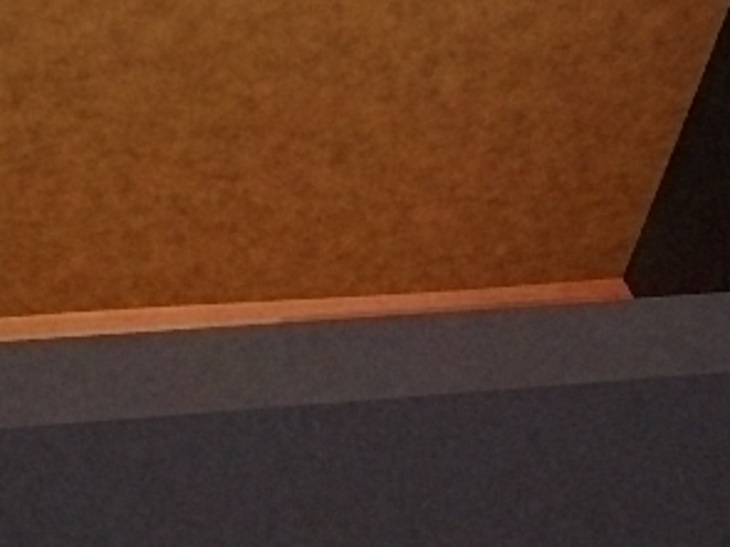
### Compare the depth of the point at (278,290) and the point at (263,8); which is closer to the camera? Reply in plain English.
Going with the point at (263,8).

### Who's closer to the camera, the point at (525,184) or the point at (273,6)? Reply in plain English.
Looks like the point at (273,6).

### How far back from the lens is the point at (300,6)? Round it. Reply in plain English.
Roughly 0.31 m.

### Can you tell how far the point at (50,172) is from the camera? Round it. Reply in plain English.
0.33 m, roughly.

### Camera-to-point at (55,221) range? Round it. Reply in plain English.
Somewhere near 0.35 m.

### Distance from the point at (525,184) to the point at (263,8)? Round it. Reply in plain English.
About 0.10 m apart.

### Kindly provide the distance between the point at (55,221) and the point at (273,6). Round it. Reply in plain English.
About 0.09 m, straight-line.

